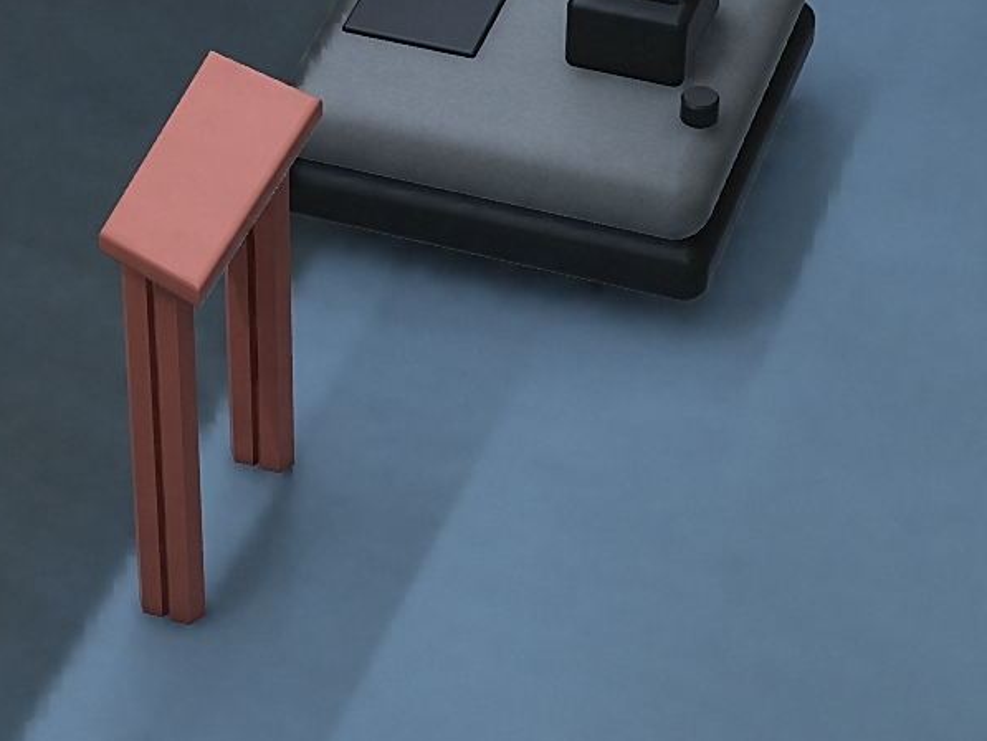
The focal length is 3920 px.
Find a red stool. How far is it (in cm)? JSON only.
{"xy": [199, 194], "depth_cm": 357.4}
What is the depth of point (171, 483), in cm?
368.7
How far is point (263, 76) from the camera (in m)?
3.71
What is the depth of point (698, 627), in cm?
377.3
